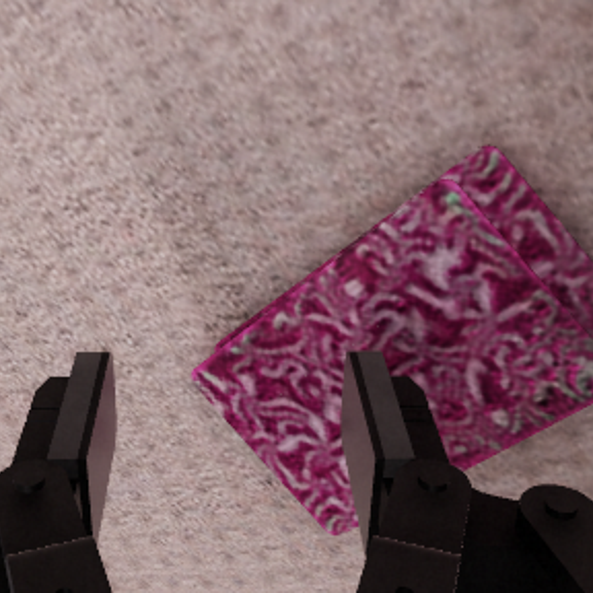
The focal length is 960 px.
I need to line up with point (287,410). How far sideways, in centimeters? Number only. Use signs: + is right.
1.5
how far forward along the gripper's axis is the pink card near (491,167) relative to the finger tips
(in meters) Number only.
0.019
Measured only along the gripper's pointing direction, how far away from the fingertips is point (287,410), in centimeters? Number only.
3.3
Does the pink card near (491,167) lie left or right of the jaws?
right
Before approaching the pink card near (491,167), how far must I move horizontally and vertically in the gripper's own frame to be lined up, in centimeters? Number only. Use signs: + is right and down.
(5.2, -4.2)
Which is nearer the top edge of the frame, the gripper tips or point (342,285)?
point (342,285)
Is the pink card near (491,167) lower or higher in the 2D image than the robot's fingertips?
higher
